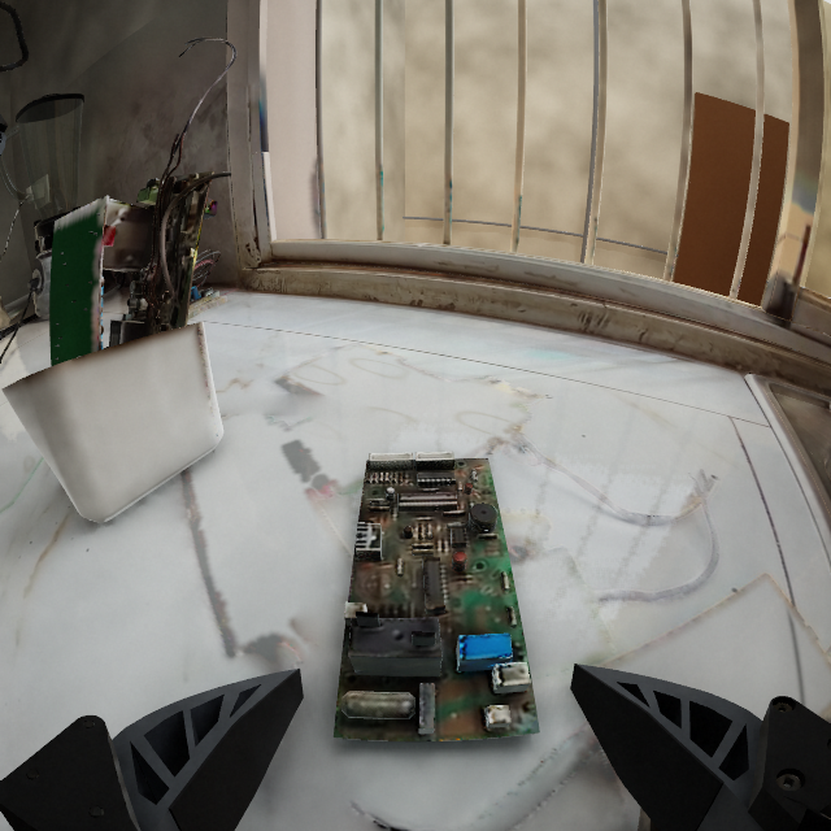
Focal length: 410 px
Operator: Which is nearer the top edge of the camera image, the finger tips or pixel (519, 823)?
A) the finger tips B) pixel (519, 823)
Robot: A) the finger tips
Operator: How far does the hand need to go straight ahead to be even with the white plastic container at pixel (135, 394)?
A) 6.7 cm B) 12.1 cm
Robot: A) 6.7 cm
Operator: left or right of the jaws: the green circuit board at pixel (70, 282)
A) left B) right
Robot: A) left
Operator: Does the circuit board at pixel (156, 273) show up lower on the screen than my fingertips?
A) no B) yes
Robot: A) no
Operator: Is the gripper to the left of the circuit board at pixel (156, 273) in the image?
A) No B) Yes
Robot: A) No
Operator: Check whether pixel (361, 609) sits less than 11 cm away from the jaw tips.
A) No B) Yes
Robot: B) Yes
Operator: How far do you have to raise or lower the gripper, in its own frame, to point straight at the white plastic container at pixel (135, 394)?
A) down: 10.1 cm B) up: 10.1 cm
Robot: B) up: 10.1 cm
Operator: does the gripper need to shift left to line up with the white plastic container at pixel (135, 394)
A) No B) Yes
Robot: B) Yes
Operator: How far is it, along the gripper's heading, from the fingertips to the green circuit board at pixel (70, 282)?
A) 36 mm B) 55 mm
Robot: B) 55 mm
